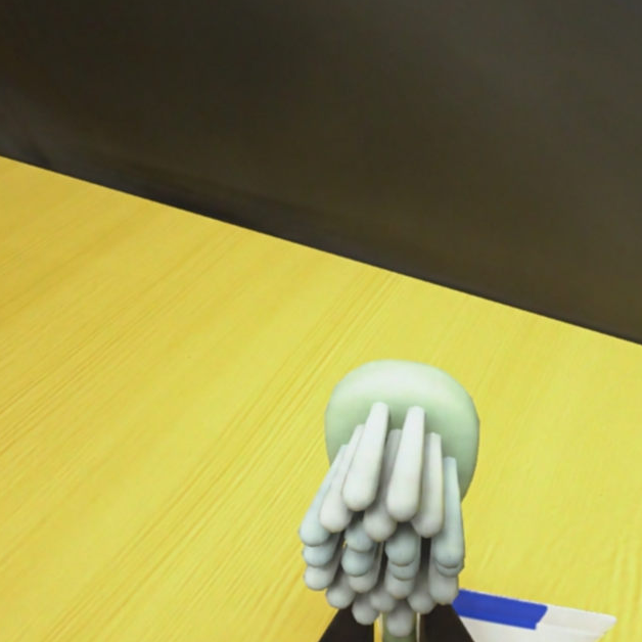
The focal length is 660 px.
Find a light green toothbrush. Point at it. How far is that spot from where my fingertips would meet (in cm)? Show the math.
Where the fingertips would meet: at (396, 614), depth ≈ 10.8 cm
Light green toothbrush: at (417, 489), depth ≈ 4.8 cm
Ahead = object depth − fingertip depth = 4.8 − 10.8 = -6.0 cm
Right of the fingertips ≈ 0.1 cm
Down from the fingertips ≈ -3.1 cm
Total distance = √(ahead² + right² + down²) = √((-6.0)² + 0.1² + (-3.1)²) = 6.8 cm
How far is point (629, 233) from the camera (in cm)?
39.8
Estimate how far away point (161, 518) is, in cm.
36.7
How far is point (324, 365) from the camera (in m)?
0.45
